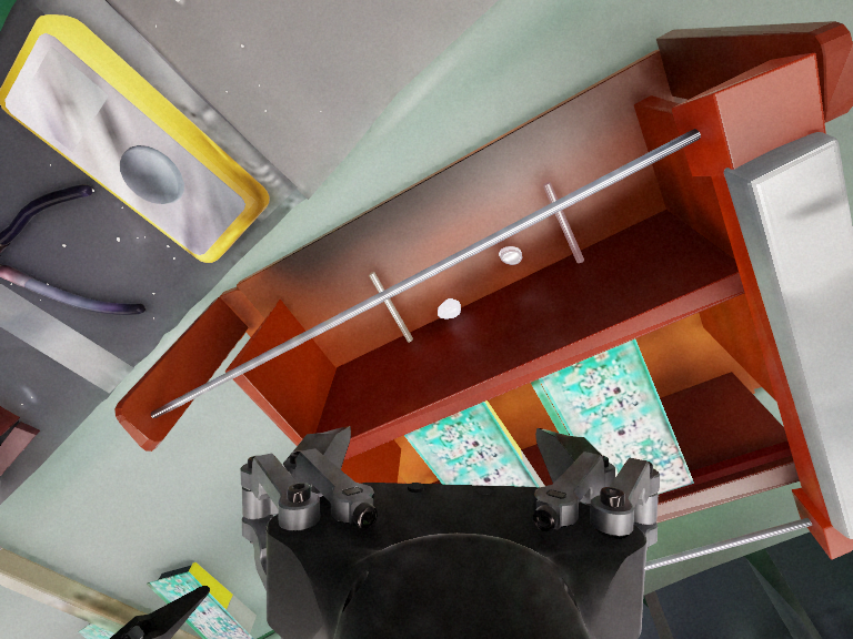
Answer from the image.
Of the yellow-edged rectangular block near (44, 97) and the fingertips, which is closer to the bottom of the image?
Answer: the fingertips
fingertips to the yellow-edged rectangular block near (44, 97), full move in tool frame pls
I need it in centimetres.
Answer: left: 26.6 centimeters, up: 19.7 centimeters and forward: 9.9 centimeters
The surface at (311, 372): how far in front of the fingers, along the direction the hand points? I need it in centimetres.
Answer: roughly 18.5 centimeters
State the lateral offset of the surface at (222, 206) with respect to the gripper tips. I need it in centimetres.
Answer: left: 16.4 centimeters
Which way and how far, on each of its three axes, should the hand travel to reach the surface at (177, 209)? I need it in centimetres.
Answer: left: 19.9 centimeters, up: 12.8 centimeters and forward: 13.5 centimeters
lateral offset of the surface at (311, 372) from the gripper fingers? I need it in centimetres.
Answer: left: 11.2 centimeters
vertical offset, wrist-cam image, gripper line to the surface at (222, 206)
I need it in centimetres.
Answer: up: 12.9 centimeters
